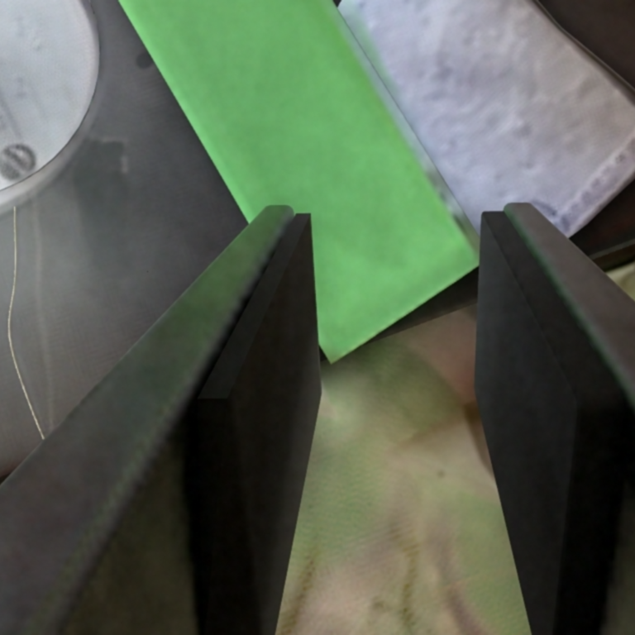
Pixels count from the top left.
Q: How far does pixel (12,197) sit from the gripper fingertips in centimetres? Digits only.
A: 9.3
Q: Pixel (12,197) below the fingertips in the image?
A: no
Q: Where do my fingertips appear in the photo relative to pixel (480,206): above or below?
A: below
